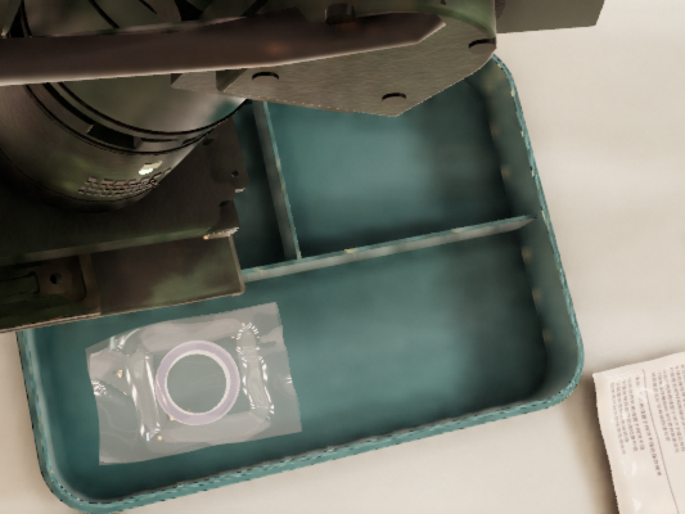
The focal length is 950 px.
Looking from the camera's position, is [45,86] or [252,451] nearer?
[45,86]

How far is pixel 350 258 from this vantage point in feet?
1.290

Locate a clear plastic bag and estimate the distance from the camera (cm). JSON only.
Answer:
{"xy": [216, 373], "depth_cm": 36.8}

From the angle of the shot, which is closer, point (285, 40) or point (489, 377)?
point (285, 40)

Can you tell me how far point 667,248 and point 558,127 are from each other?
0.074 meters

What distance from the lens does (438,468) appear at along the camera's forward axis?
15.63 inches

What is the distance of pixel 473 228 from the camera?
1.278 ft

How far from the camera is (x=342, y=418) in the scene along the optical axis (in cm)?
39.0

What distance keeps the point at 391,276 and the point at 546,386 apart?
0.080 m

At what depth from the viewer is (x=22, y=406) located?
1.211 feet

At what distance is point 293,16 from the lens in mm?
120

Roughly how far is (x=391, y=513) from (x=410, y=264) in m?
0.104

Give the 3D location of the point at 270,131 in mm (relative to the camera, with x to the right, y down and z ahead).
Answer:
(-29, -50, 380)

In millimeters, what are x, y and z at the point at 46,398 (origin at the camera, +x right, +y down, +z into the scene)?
(-115, 55, 368)

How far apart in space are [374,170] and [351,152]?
13mm

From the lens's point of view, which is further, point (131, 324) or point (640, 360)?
point (640, 360)

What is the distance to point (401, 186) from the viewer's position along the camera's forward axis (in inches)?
16.28

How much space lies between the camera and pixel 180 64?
0.127 metres
